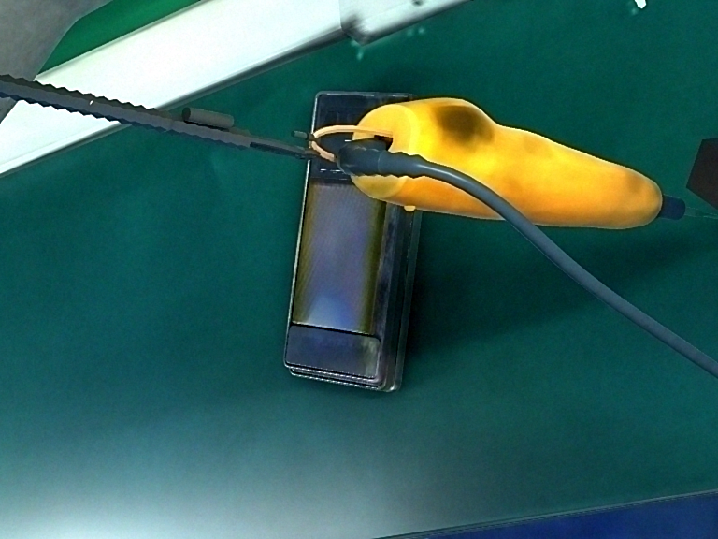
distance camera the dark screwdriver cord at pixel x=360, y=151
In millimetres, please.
685mm
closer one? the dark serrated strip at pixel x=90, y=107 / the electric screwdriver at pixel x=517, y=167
The dark serrated strip
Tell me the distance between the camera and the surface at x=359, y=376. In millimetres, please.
1089mm
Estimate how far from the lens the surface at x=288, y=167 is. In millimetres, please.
1178mm
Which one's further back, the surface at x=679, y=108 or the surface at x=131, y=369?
The surface at x=131, y=369
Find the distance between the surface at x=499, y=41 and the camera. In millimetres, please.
1066mm
